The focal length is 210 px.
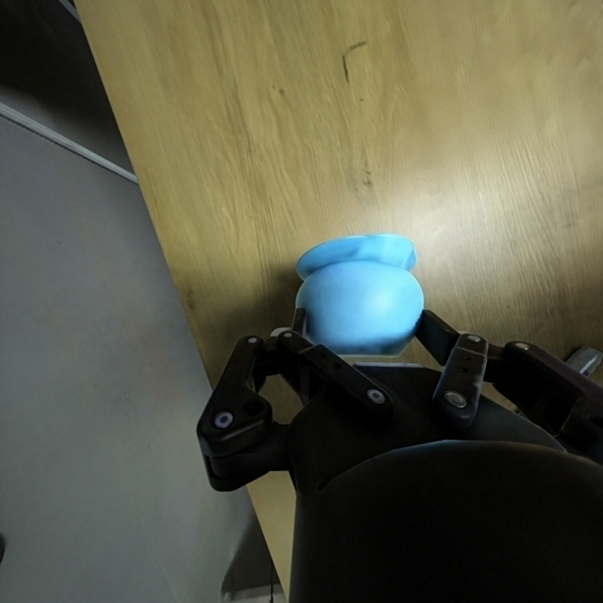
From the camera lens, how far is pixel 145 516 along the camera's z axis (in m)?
0.488

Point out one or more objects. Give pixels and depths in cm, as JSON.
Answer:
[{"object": "small blue pot", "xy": [382, 312], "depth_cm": 13.1}]

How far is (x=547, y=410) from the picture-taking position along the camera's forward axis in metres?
0.088

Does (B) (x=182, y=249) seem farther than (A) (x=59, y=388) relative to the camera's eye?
No

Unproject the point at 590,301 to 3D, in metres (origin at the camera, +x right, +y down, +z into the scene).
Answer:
(0.320, 0.000, 0.236)

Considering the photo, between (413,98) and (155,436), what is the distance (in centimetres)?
83.7

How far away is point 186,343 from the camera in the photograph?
2.600 feet

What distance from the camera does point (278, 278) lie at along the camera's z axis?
0.848 feet

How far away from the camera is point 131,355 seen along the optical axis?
0.572m

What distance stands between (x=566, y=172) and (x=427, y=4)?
0.220 m

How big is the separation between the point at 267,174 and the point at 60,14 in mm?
1172

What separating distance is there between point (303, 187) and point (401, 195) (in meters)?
0.109

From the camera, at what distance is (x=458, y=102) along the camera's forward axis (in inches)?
8.67

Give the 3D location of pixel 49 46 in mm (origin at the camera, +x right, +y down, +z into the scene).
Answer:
(-728, -737, 616)

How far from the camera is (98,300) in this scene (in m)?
0.533

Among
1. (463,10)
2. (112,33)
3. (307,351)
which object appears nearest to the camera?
(307,351)

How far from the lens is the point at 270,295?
0.262 metres

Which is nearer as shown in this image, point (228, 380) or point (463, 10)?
point (228, 380)
